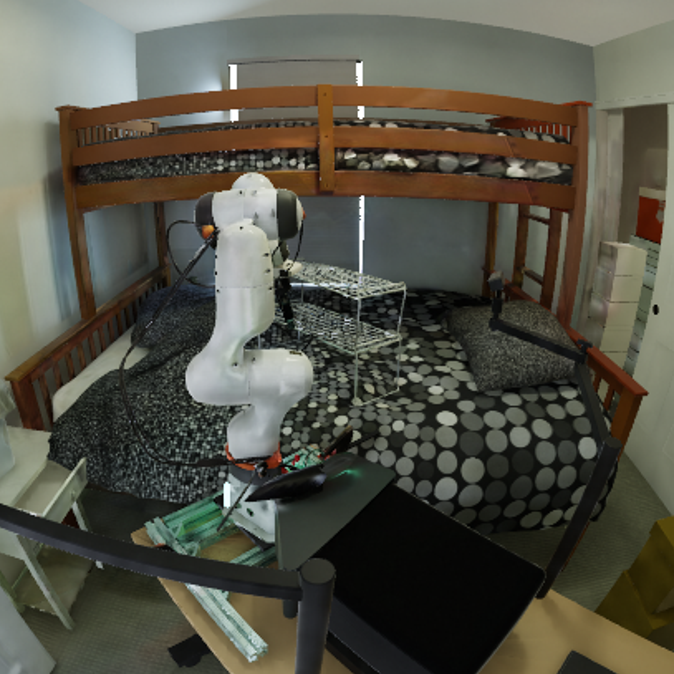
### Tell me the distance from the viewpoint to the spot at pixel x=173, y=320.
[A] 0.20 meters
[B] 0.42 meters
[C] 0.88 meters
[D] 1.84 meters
D

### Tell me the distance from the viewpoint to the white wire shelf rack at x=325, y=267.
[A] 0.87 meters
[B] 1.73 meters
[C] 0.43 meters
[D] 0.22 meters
B

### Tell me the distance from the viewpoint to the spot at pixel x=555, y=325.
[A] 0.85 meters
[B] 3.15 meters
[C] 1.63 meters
C

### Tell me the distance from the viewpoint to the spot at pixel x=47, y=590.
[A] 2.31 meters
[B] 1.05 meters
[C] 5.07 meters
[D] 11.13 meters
B

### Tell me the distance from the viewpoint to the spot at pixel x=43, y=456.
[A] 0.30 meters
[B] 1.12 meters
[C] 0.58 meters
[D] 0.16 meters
B

